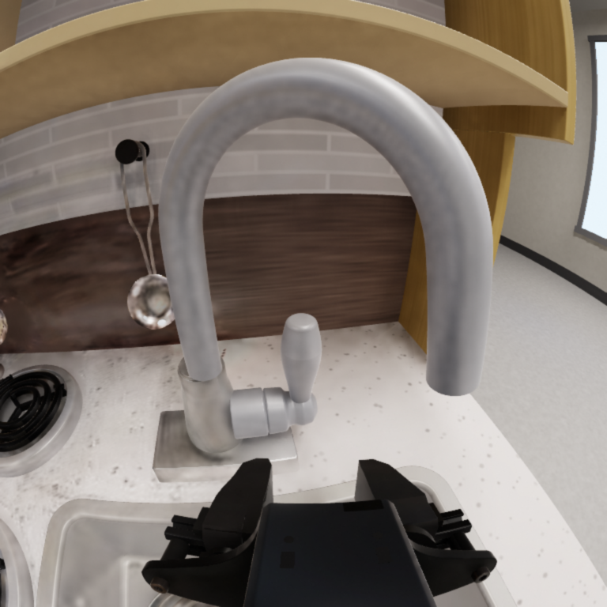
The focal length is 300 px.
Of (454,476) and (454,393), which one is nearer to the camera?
(454,393)

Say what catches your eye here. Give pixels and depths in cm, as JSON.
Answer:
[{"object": "tap lever", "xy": [294, 359], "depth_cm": 14.9}, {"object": "tap spout", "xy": [456, 238], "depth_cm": 6.3}]

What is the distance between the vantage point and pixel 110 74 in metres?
0.100

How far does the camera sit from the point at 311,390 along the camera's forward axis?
168 mm

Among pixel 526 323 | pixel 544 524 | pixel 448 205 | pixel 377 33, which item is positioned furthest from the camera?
pixel 526 323

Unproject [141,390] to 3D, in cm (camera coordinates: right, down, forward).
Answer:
(-14.1, 7.6, 23.2)

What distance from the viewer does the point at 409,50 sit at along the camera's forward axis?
9.4cm

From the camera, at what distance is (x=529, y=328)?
1.418 meters

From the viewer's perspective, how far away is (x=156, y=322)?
221 millimetres

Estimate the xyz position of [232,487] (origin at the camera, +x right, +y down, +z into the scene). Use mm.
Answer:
(-25, 64, 91)

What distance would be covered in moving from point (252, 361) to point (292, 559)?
0.241 meters

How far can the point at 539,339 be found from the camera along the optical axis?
131.8 centimetres

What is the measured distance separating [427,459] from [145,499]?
0.626 ft

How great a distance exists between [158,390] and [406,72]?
29.2cm

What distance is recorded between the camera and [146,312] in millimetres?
219

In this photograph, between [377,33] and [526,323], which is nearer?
[377,33]

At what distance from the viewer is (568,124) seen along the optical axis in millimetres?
102

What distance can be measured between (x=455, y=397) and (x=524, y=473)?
0.302 ft
